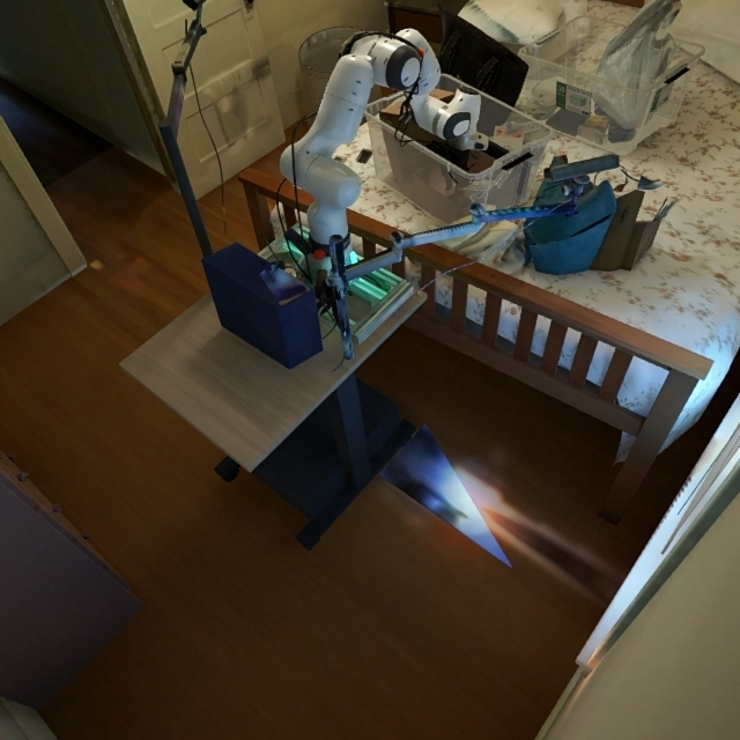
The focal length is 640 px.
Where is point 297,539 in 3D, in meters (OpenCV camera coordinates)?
(-0.255, 0.597, 2.256)

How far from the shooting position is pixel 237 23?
10.686 ft

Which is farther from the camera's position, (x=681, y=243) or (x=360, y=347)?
(x=681, y=243)

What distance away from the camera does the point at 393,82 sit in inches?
62.69

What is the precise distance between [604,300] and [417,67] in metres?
0.839

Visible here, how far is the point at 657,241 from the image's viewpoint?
2.016 metres

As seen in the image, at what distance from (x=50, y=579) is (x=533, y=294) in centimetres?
157.6

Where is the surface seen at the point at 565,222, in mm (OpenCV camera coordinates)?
(548, -413, 1790)

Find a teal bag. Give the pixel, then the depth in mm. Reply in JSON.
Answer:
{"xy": [585, 242], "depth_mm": 1855}

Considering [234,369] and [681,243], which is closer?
[234,369]

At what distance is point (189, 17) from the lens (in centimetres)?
303.8

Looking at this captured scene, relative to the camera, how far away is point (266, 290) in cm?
165.7

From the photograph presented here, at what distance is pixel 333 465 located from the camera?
7.335 feet

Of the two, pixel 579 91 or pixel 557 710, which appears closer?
pixel 557 710

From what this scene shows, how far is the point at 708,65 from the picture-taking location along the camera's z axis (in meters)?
2.703

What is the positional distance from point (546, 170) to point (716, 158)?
4.150ft

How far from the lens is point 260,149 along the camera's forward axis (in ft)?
12.412

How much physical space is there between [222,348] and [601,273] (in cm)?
116.6
